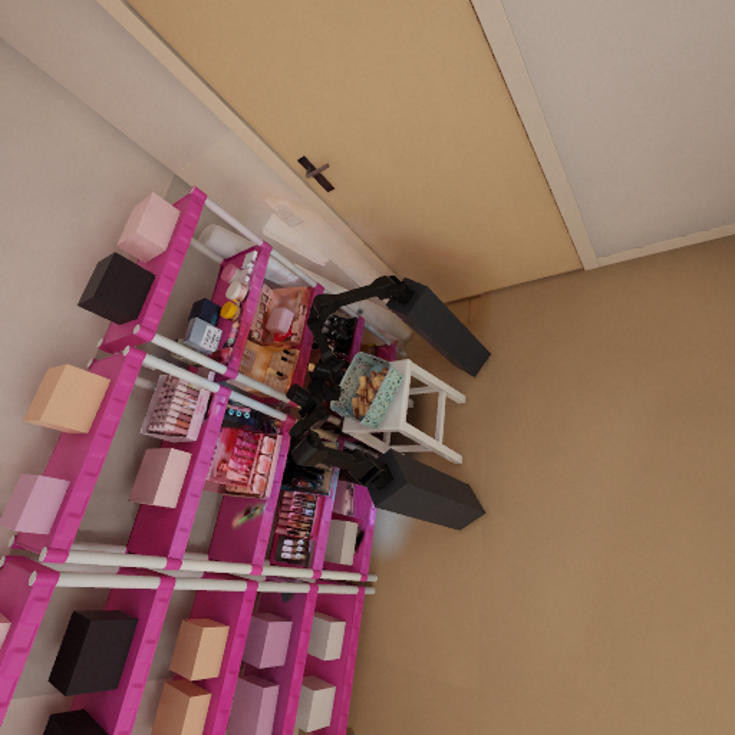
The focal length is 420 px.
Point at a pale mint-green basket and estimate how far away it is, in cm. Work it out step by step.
Pixel: (350, 388)
Opposite edges: (351, 421), (382, 359)
Size in the image = sqrt((382 - 351)^2 + (421 - 359)^2) = 69 px
Real size ≈ 27.8 cm
Depth = focal length * real size / size in the image = 420 * 27.8 / 69 = 169.2 cm
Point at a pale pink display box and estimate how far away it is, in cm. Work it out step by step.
Pixel: (193, 427)
Opposite edges: (166, 440), (184, 386)
Size in the image = sqrt((184 - 166)^2 + (440 - 386)^2) = 57 px
Real size ≈ 19.9 cm
Depth = focal length * real size / size in the image = 420 * 19.9 / 57 = 146.6 cm
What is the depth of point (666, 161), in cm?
141.0
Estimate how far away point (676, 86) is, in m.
1.199
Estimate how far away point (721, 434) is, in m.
1.419
